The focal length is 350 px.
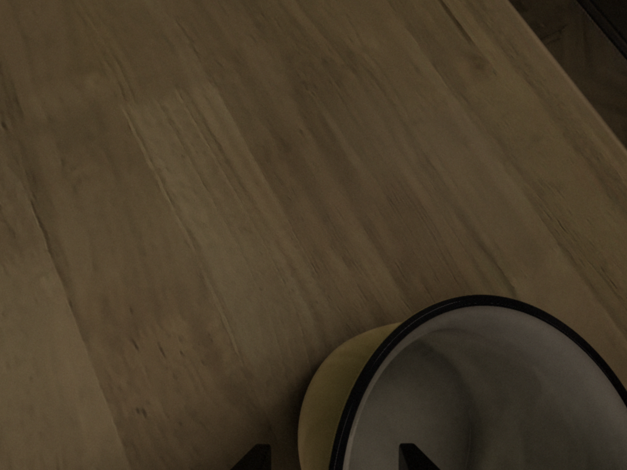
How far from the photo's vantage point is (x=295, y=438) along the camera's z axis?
0.521ft

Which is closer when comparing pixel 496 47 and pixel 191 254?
pixel 191 254

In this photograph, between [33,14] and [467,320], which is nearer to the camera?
[467,320]

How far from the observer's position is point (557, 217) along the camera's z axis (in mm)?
225

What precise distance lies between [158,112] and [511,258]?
0.723ft

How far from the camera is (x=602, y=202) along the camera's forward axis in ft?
0.78

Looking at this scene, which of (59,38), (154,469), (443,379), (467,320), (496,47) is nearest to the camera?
(467,320)

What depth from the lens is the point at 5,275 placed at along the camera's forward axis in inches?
6.20

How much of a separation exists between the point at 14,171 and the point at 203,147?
0.274ft

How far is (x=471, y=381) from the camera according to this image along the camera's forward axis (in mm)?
159

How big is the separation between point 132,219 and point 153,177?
2.4 cm

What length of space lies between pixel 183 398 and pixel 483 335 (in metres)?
0.12

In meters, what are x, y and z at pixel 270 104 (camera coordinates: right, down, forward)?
(-0.025, -0.078, 0.208)

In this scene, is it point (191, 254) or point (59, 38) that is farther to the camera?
point (59, 38)

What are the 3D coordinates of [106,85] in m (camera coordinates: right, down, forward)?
(-0.110, -0.081, 0.192)

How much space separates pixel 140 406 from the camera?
6.00 inches

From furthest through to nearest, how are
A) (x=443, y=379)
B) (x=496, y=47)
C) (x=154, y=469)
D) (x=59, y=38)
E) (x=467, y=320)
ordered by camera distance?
(x=496, y=47)
(x=59, y=38)
(x=443, y=379)
(x=154, y=469)
(x=467, y=320)

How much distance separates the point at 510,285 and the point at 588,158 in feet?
0.44

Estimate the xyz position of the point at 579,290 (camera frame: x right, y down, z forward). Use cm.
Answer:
(16.6, 3.5, 21.0)

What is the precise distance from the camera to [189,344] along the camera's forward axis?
0.16 m

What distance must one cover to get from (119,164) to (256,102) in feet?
0.27

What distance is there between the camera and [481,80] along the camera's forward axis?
0.820 ft

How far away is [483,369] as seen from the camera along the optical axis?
0.480 feet
